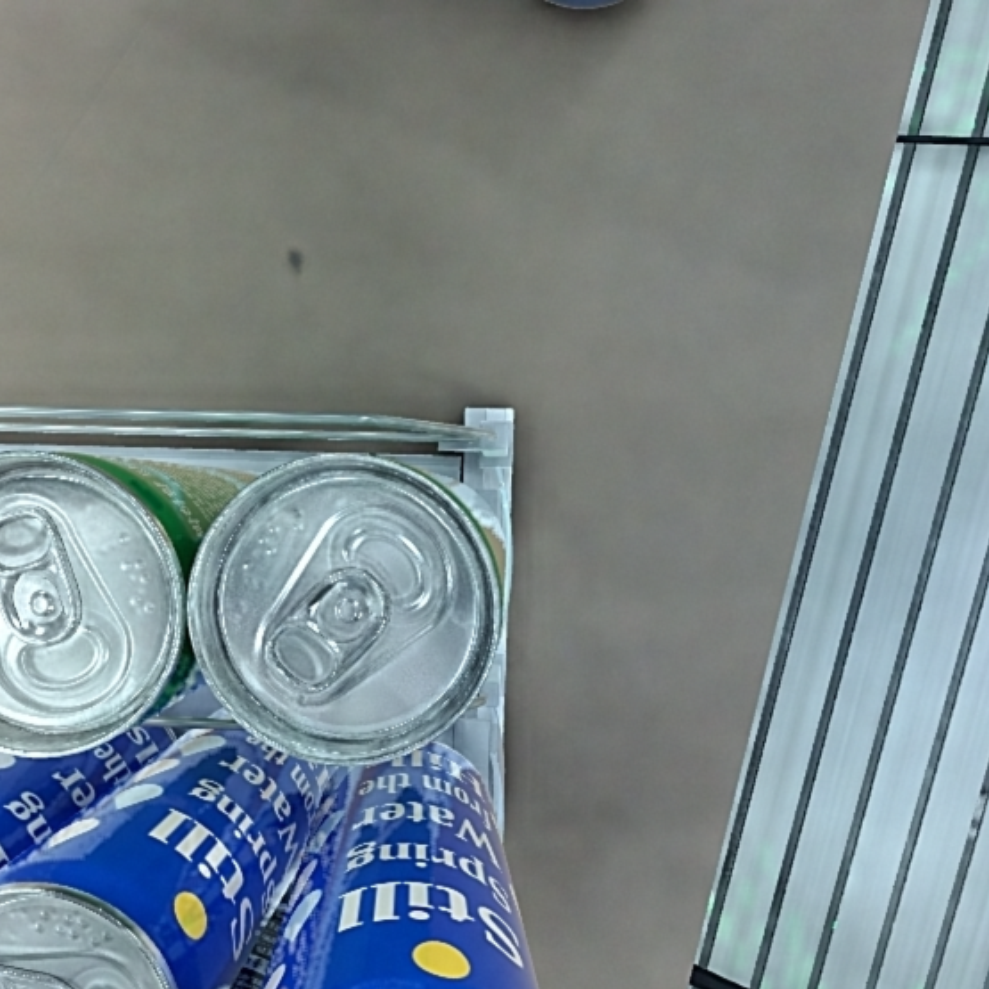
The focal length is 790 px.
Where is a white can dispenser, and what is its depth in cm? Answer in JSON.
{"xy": [492, 446], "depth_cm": 22.5}
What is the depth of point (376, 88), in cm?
26.0
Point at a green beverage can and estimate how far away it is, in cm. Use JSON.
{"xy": [294, 594], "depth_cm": 13.4}
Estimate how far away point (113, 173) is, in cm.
26.7
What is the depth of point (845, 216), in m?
0.257
